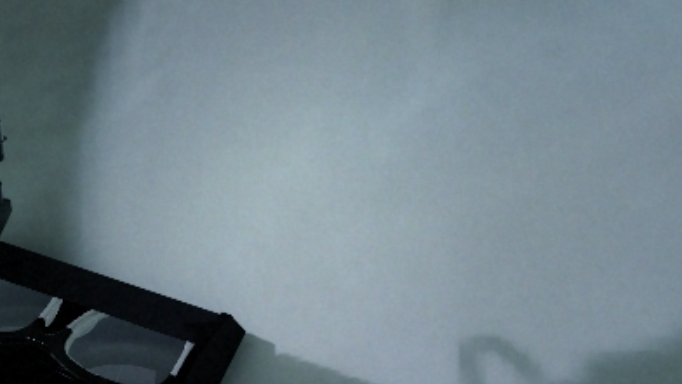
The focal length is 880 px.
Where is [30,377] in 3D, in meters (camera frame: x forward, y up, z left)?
(0.376, -0.081, 0.136)

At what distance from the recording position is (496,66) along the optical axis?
42.0 cm

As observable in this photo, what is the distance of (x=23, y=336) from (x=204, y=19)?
0.208 meters

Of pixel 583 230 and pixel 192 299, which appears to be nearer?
pixel 583 230

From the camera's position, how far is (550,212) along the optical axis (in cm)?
37.1

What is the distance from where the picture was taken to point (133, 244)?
0.417 metres

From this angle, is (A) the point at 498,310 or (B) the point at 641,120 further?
(B) the point at 641,120

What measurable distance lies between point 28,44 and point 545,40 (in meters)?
0.296

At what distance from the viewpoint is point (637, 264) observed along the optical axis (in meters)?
0.350

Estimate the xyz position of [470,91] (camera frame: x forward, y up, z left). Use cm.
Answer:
(41.6, 4.7, -6.0)

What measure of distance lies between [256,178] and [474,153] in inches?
4.06

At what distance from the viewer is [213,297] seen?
390 millimetres

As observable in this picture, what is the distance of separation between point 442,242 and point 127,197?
16.2 cm

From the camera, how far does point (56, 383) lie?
381mm

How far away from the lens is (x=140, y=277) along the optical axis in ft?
1.329

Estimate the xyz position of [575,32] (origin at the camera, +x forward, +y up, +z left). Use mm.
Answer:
(423, 75, -109)

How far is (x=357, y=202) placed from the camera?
396mm

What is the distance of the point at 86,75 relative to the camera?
490 mm

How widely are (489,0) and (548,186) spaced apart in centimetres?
11.3

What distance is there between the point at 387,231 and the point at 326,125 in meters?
0.071

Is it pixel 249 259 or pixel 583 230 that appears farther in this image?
pixel 249 259
